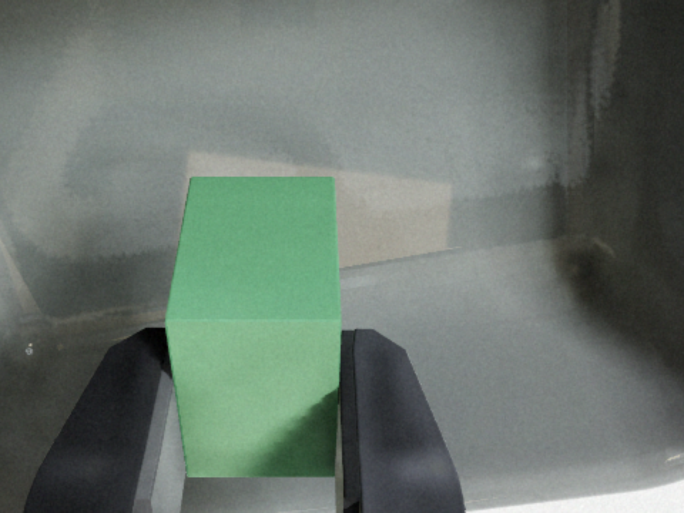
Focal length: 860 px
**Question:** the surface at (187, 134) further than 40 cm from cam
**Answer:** no

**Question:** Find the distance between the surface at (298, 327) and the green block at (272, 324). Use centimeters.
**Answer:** 0.4

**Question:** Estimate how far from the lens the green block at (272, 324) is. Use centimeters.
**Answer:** 12.5

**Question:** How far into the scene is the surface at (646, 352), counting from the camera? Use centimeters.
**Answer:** 24.1

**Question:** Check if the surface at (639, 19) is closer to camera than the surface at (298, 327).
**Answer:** no

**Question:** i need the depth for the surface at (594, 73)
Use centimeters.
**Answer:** 22.4

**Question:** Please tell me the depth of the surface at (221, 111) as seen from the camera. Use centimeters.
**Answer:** 22.9

